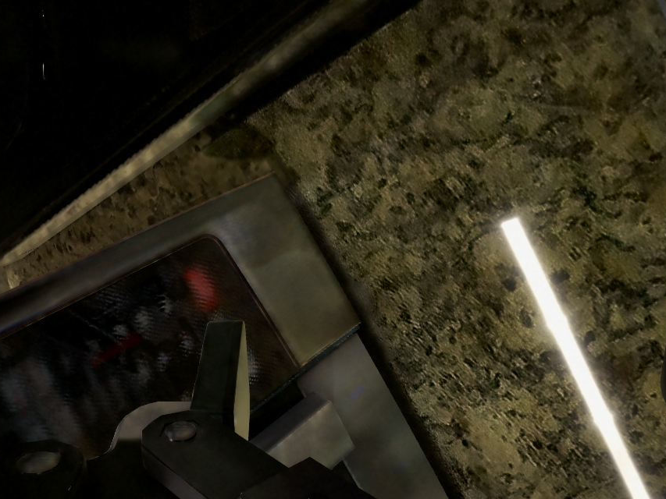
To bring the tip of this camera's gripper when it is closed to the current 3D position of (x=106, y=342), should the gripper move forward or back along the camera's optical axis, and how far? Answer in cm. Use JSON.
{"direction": "forward", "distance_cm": 14.8}

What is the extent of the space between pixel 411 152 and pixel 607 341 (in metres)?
0.130

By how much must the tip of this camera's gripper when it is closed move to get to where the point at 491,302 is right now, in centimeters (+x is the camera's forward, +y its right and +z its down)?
(22.3, 5.6, 1.0)

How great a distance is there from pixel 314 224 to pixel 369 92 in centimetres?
9.1

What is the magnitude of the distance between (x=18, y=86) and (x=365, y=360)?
245mm

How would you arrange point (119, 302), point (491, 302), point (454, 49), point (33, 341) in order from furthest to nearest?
point (491, 302) > point (454, 49) > point (119, 302) > point (33, 341)

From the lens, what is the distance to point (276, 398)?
370mm

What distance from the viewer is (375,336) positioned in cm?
45.1

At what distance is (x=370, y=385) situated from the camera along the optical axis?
41.1cm

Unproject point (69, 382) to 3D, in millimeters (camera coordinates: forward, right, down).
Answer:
(303, -104, 53)

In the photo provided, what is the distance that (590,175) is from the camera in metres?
0.338

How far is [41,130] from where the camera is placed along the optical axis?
18.70 inches

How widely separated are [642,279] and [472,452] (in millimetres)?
152

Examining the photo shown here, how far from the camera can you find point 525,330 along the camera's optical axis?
1.272 feet

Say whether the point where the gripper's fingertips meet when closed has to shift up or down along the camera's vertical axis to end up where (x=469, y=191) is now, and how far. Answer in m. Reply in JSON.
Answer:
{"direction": "up", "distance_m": 0.046}

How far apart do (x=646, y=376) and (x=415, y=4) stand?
0.203m

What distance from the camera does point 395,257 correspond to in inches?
16.53

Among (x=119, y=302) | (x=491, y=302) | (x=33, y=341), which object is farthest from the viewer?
(x=491, y=302)

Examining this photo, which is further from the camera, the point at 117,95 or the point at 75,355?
the point at 117,95

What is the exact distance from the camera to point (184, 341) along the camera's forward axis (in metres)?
0.343

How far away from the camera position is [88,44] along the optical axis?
1.369 ft

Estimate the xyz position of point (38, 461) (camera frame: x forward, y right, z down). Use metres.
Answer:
(0.103, -0.040, 0.028)

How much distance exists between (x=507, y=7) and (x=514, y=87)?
35 mm

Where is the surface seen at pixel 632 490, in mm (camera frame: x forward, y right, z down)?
(386, 148, 119)

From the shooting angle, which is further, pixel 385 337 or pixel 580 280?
pixel 385 337

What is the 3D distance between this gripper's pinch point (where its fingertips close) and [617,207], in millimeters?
196

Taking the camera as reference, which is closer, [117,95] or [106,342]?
[106,342]
